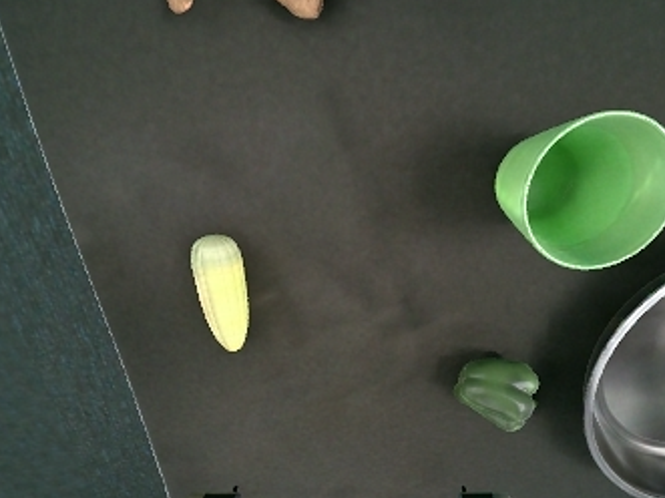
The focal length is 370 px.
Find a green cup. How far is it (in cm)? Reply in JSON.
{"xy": [545, 187], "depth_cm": 25.5}
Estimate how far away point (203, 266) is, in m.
0.243
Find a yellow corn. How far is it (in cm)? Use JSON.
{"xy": [219, 256], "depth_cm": 24.5}
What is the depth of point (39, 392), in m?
0.997
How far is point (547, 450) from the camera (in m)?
0.340
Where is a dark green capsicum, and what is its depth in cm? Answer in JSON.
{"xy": [505, 394], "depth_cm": 26.6}
